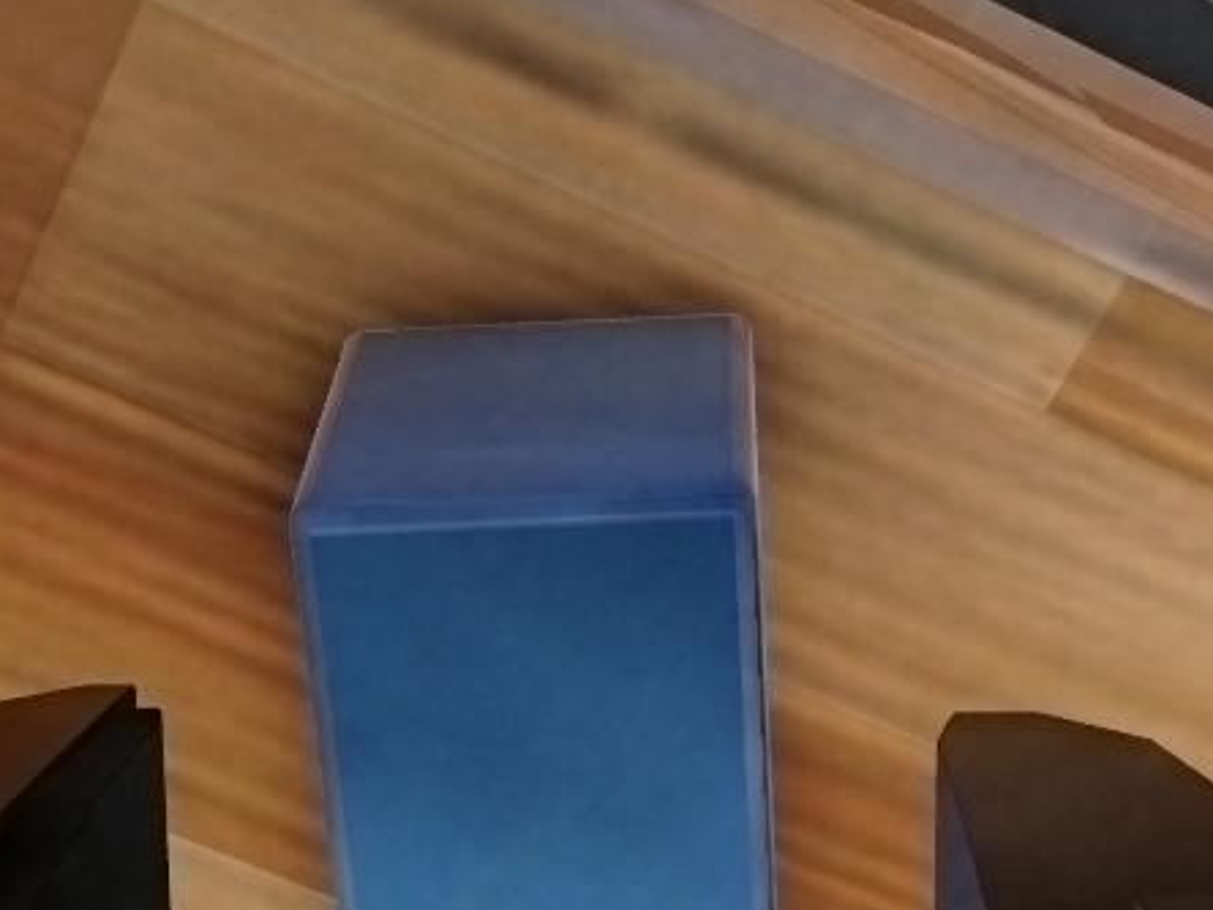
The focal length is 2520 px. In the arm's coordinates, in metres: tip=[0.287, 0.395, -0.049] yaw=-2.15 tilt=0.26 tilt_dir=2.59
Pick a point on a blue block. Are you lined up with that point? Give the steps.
Blue block: at (571, 843)
Where the gripper would land: (567, 715)
Gap right in the picture ≈ 0.000 m
Gap up in the picture ≈ -0.009 m
Picture right, in the arm's axes = (cos(yaw), sin(yaw)) = (cos(-2.15), sin(-2.15)) = (-0.547, -0.837)
Picture up, in the arm's axes = (-sin(yaw), cos(yaw)) = (0.837, -0.547)
Move = gap right * picture right + gap up * picture up = 0.000 * (-0.547, -0.837) + (-0.009) * (0.837, -0.547) = (-0.008, 0.005) m
Target = tip + move = (0.287, 0.395) + (-0.008, 0.005) = (0.279, 0.400) m
Distance to move = sqrt((-0.008)^2 + 0.005^2) = 0.009 m
Lined up (within 0.02 m)? 0.009 < 0.02, so yes
